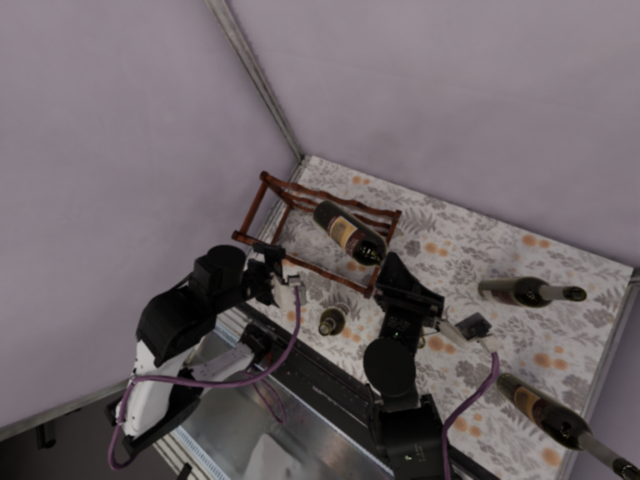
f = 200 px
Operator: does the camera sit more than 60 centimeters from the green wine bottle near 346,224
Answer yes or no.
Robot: no
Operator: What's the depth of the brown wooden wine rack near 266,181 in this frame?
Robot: around 64.6 centimeters
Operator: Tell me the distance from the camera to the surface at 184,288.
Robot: around 33.0 centimeters
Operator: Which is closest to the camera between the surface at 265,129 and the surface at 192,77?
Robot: the surface at 192,77
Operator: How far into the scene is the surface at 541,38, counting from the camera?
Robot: around 28.3 centimeters
